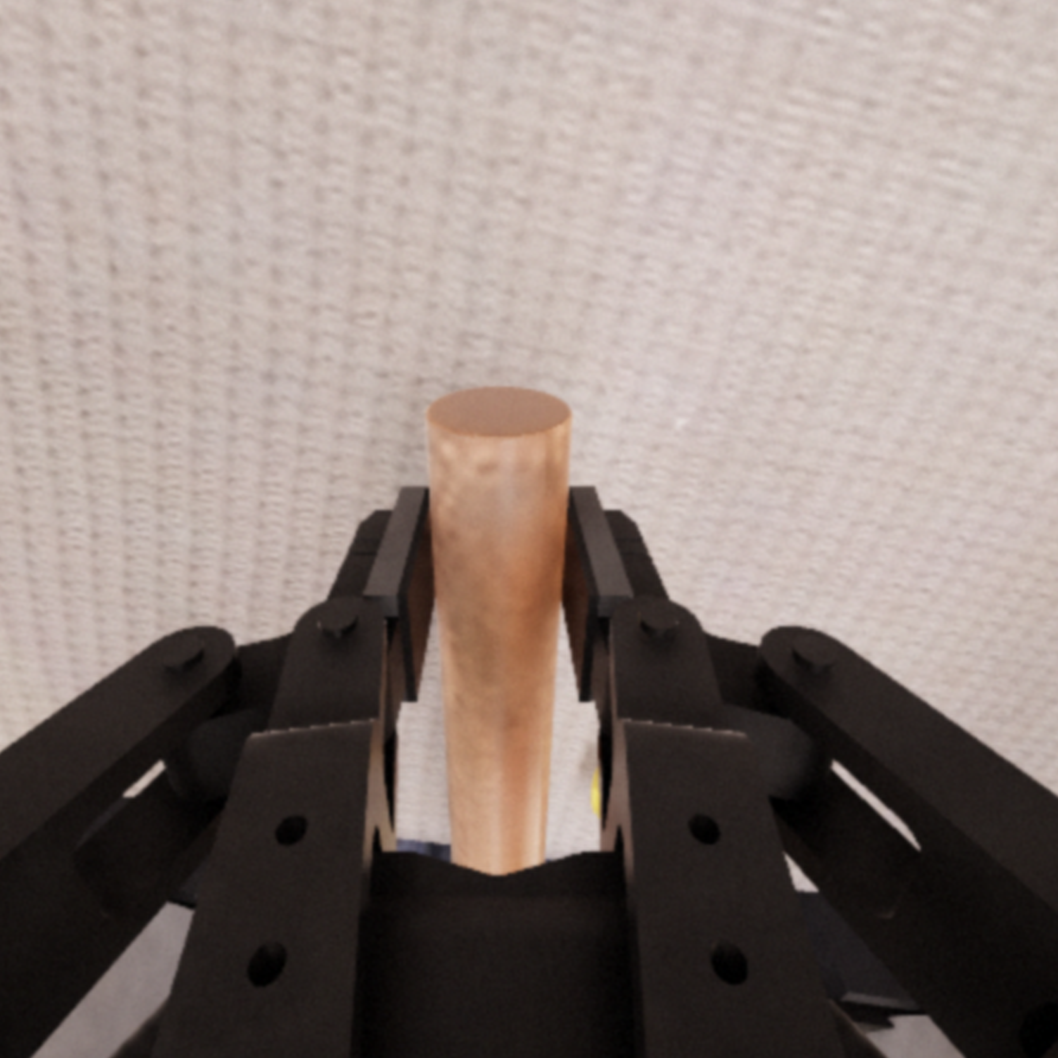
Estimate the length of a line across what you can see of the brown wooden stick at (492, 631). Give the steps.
True span ≈ 2.4 cm
Edges: (439, 631), (559, 631)
Span in the image = 559 - 439 = 120 px
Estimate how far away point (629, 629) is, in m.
0.074
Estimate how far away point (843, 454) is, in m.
0.189
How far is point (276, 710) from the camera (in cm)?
6.3
